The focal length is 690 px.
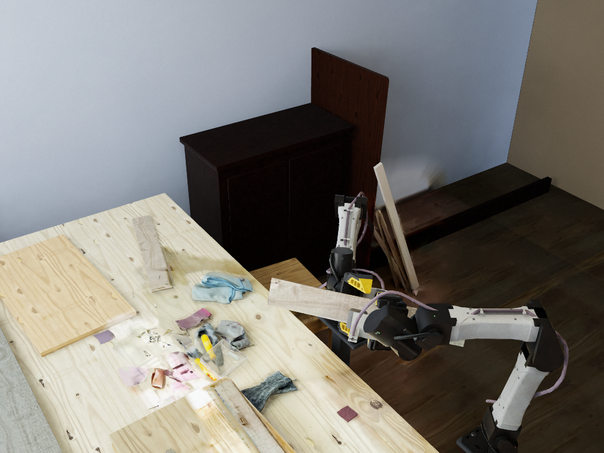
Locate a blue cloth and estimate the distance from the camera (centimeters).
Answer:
[220, 289], 218.2 centimeters

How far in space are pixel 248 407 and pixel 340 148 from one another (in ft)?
5.82

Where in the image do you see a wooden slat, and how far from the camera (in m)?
[265, 446], 1.595 m

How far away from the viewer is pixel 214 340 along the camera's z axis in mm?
1995

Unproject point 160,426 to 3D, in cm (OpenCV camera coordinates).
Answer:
(-34.2, 48.3, 165.8)

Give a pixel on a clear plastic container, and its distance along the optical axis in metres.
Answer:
(227, 355), 1.946 metres

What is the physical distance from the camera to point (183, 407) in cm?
170.9

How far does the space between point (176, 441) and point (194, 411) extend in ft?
0.32

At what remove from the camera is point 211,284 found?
7.215 ft

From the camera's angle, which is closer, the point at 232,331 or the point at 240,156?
the point at 232,331

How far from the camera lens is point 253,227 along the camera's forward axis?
10.326 feet

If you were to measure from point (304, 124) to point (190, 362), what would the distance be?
1.57m

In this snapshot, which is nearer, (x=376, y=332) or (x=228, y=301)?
(x=376, y=332)

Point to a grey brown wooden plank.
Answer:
(295,301)

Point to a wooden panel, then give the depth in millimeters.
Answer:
(72, 312), 2092 millimeters

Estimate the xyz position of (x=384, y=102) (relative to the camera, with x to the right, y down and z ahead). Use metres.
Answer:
(0.366, -0.548, 3.032)

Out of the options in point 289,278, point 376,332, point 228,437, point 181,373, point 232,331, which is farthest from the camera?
point 289,278

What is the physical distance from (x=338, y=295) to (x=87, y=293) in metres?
0.94

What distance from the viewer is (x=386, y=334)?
1408 millimetres

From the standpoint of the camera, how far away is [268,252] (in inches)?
128.79

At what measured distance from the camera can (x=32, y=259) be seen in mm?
2323

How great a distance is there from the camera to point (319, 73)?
332.9 centimetres
